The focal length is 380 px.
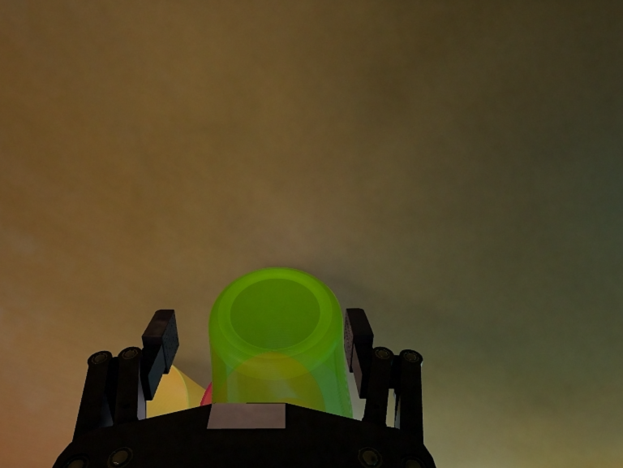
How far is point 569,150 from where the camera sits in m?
0.133

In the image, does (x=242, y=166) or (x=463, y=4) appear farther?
(x=242, y=166)

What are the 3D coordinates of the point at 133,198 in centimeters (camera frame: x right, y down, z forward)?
(-6.9, -1.4, 13.9)

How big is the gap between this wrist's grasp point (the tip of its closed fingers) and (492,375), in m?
0.187

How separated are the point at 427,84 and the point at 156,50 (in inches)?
3.07

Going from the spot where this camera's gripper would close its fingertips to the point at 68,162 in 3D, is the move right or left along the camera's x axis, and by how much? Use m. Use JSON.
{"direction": "left", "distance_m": 0.065}

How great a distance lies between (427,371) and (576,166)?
0.165 metres

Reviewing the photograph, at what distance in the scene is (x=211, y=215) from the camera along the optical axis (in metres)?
0.148

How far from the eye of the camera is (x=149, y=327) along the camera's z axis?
0.137 m

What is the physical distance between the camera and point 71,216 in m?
0.145

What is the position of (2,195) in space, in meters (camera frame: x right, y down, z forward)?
(-0.119, -0.015, 0.135)

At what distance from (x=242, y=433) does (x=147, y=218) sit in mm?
91

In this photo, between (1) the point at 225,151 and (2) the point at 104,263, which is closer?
(1) the point at 225,151

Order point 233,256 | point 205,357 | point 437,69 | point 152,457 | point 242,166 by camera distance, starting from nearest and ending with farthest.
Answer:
point 152,457, point 437,69, point 242,166, point 233,256, point 205,357

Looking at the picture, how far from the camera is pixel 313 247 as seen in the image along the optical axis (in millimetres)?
163

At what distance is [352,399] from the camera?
28.9cm

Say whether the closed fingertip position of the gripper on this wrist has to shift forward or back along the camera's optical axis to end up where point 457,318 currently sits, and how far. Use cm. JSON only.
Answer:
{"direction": "forward", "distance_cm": 5.5}

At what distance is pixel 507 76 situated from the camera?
0.113 metres

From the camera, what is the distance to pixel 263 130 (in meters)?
0.122

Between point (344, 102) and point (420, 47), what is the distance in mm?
25

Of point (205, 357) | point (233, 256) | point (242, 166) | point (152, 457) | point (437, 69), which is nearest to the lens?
point (152, 457)

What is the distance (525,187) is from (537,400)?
0.743ft

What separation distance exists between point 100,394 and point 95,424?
0.011 meters

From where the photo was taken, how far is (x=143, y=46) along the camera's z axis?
3.97 inches

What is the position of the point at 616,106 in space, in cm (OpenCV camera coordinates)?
(9.2, -3.9, 12.2)

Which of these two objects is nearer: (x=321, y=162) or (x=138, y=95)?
(x=138, y=95)

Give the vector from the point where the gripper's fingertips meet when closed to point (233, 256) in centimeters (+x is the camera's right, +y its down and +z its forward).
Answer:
(-1.4, -2.9, 1.2)
